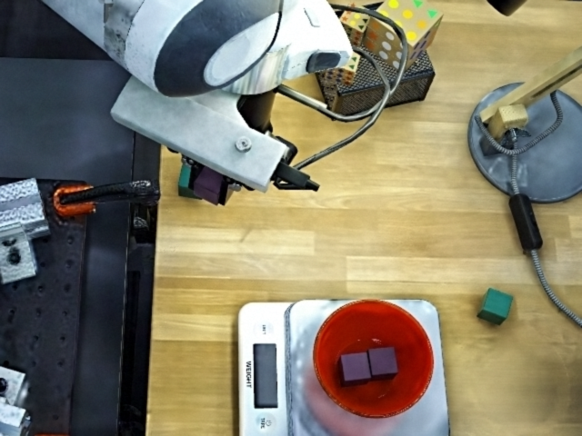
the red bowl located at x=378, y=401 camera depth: 0.919 m.
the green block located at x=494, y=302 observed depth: 0.976 m.
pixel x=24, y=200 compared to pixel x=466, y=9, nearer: Pixel x=24, y=200.
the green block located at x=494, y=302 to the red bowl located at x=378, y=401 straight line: 0.161 m.
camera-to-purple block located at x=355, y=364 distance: 0.906 m.
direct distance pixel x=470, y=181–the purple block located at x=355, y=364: 0.269 m.
